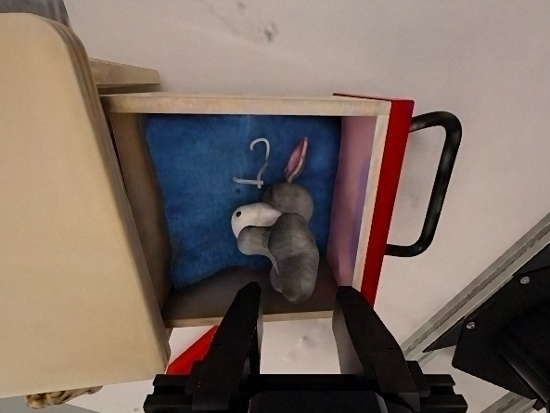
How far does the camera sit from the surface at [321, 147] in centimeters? 14.6
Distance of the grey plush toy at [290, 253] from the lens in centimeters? 11.8
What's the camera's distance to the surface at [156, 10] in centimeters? 15.7
